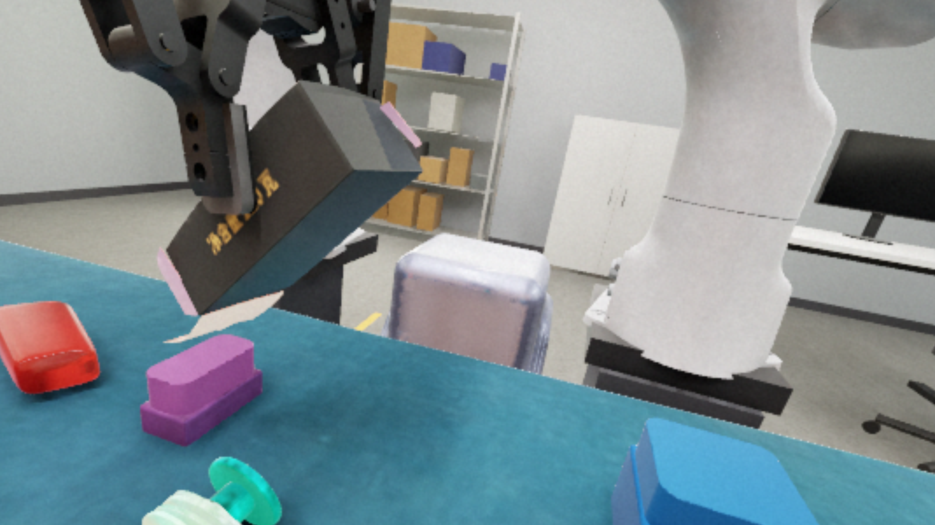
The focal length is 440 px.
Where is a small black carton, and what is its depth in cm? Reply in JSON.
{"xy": [338, 156], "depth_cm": 14.6}
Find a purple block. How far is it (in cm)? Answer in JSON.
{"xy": [223, 373], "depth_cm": 26.5}
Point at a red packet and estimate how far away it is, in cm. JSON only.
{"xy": [28, 356], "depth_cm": 26.0}
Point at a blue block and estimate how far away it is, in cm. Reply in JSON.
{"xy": [704, 517], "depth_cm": 17.9}
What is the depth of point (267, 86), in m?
0.46
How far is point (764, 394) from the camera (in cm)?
38.5
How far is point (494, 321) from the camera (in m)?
0.57
